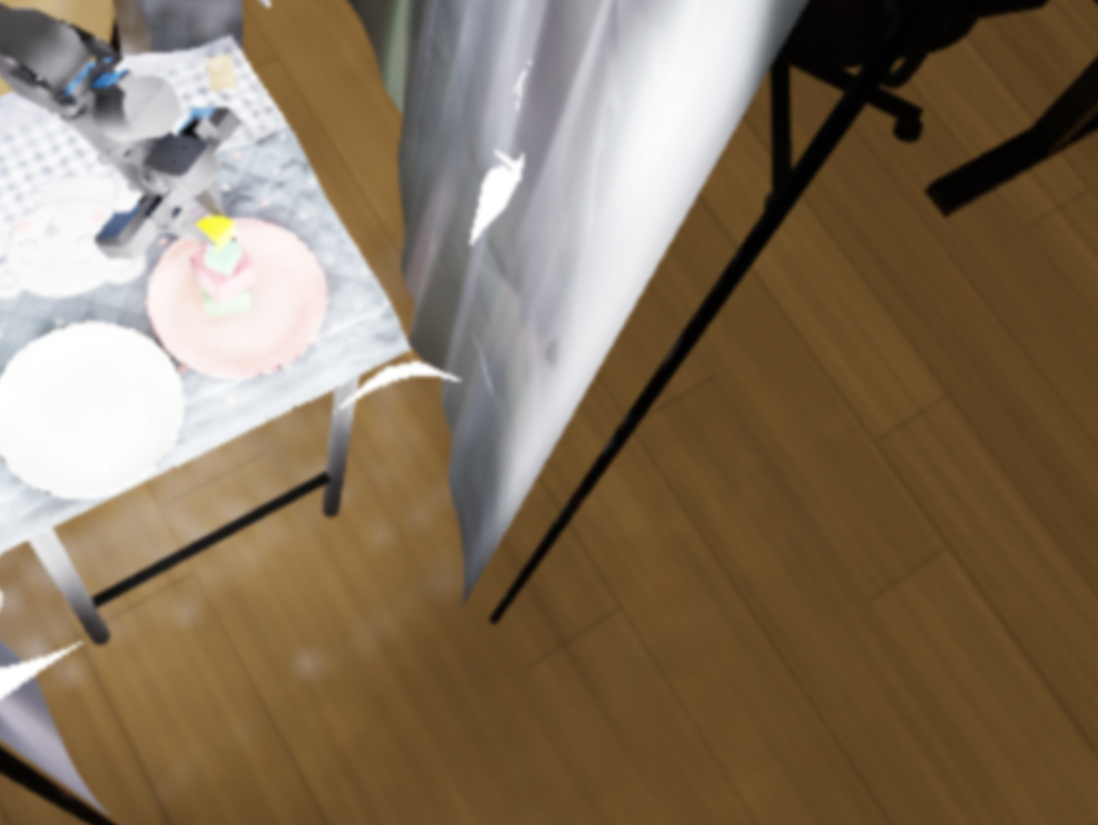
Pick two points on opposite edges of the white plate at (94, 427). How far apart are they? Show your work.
Actual size ≈ 19.6 cm
Edge pixels: (87, 323), (87, 498)
Size in pixels = 498 − 323 = 175 px
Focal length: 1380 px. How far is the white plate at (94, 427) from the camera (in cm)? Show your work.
Distance = focal length × actual size ÷ size in pixels = 1380 × 19.6 ÷ 175 = 154.6 cm
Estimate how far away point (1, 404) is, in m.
1.472
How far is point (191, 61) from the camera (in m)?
1.724
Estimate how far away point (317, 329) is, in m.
1.565
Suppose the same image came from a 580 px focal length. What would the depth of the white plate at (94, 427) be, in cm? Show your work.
Distance = focal length × actual size ÷ size in pixels = 580 × 19.6 ÷ 175 = 65.0 cm
